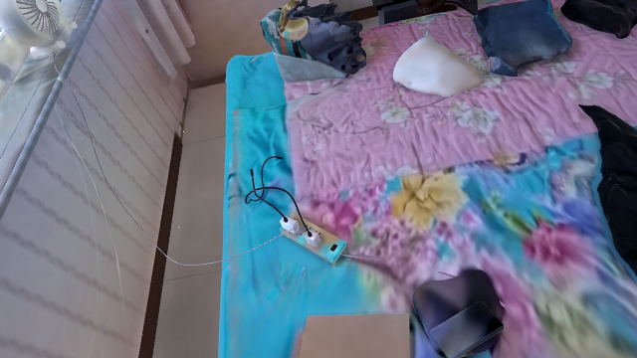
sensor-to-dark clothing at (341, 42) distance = 1.36 metres
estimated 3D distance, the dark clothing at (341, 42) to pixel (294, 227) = 0.71 metres
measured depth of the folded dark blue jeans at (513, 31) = 1.33 metres
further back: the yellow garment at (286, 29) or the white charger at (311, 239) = The yellow garment
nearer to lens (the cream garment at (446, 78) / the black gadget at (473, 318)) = The black gadget
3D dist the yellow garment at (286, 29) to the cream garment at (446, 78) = 0.57 metres
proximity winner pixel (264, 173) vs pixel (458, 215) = Pixel (458, 215)
